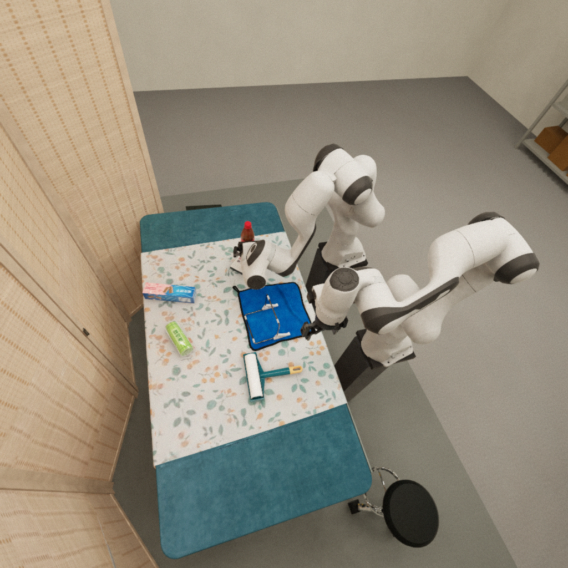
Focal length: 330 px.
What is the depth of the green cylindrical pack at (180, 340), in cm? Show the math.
True span ≈ 14.7 cm
Edge pixels: (169, 322), (188, 354)
Span in the image = √((188 - 169)² + (354 - 322)²) = 37 px
Distance = focal length · true span / span in the image = 330 · 14.7 / 37 = 131.1 cm
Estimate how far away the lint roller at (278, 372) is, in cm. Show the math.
True span ≈ 22.3 cm
Edge pixels: (246, 378), (302, 369)
Span in the image = √((302 - 246)² + (378 - 369)²) = 57 px
Distance = focal length · true span / span in the image = 330 · 22.3 / 57 = 129.1 cm
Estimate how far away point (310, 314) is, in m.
1.473
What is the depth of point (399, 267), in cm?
262.6
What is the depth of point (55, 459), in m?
1.123
